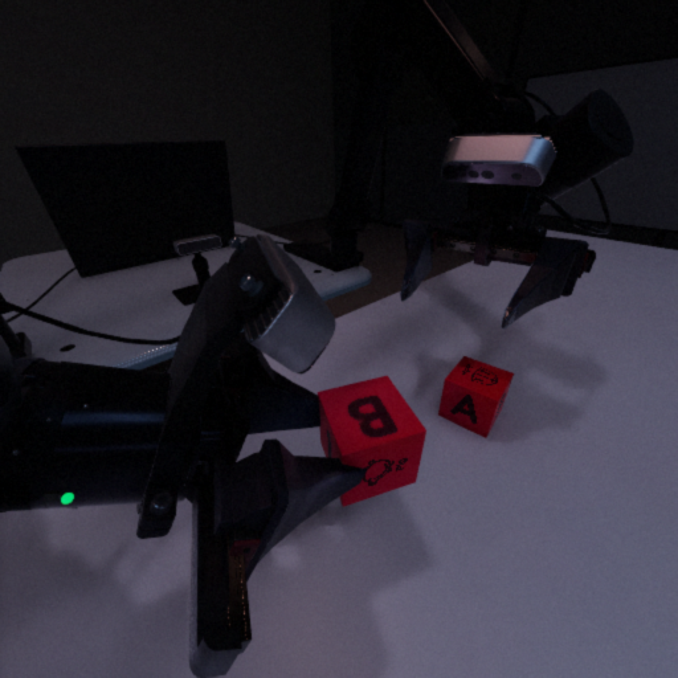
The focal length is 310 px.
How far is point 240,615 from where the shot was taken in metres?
0.10

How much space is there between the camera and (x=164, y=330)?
50.9cm

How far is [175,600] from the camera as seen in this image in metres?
0.20

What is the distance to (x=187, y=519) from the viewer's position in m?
0.25

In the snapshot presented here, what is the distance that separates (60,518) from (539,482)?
39.8 centimetres

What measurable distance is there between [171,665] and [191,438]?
160 mm

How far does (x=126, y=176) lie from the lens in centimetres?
66.1

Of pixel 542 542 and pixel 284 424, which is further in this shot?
pixel 542 542

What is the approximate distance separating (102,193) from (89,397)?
74.5 cm

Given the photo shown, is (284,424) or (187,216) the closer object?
(284,424)

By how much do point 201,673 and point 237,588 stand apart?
0.02m

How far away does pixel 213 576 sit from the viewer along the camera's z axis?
10.8cm

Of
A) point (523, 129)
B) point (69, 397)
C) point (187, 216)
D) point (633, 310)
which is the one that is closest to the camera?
point (69, 397)

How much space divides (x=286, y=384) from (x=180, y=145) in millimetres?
741

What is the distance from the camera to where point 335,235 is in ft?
2.22

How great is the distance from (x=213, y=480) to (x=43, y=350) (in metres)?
0.52

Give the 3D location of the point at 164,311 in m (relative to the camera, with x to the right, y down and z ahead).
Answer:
(-0.315, -0.049, 0.566)

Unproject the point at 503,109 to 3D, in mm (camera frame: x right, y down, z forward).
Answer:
(166, -231, 314)

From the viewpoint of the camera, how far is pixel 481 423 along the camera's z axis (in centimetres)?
30.3

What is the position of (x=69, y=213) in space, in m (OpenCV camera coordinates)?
(-0.551, -0.256, 0.639)

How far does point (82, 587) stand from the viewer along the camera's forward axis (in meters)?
0.21

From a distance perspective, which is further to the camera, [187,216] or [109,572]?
[187,216]

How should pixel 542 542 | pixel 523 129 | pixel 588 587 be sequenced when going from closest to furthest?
pixel 588 587, pixel 542 542, pixel 523 129
